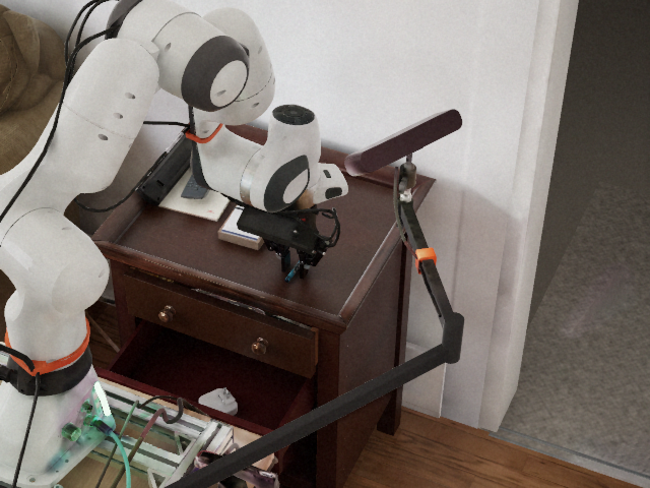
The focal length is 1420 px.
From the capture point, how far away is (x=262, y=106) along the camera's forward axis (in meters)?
2.069

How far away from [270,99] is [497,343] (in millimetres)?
1049

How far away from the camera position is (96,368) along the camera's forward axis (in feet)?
8.388

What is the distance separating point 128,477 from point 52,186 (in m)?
0.442

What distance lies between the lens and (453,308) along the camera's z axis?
2.926 metres

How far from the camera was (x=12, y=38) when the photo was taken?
2.750 m

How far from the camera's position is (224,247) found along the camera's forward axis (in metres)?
2.572

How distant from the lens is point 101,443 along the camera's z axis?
2.107 meters

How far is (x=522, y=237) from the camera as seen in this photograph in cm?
272.8

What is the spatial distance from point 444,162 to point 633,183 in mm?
1212

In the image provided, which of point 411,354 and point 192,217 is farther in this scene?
point 411,354

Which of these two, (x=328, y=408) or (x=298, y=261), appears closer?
(x=328, y=408)

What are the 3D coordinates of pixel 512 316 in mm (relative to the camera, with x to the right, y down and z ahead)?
(379, 147, 2872)

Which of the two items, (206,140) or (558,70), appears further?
(558,70)

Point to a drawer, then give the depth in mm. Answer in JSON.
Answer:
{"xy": [216, 330], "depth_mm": 2551}

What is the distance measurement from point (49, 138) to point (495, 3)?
2.984 feet

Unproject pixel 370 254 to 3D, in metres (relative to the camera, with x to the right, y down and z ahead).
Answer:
(0.082, 0.019, 2.565)

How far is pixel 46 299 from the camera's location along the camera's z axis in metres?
1.845
